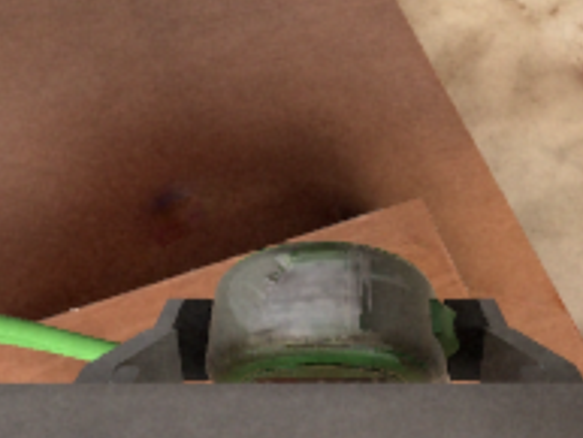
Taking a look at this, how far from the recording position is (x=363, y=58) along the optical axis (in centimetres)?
33.7

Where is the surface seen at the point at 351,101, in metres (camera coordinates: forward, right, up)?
(0.324, 0.038, 0.069)

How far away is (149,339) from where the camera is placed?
0.15 meters

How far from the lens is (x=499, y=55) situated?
45.2 centimetres

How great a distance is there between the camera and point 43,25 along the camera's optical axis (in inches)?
13.83

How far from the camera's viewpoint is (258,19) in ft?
1.15

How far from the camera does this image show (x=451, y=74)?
17.51 inches

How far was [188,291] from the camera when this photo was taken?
0.24 meters

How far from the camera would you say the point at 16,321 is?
7.46 inches

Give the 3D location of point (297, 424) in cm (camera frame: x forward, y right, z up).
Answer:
(10.8, 0.2, -3.8)

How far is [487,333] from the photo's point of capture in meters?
0.15
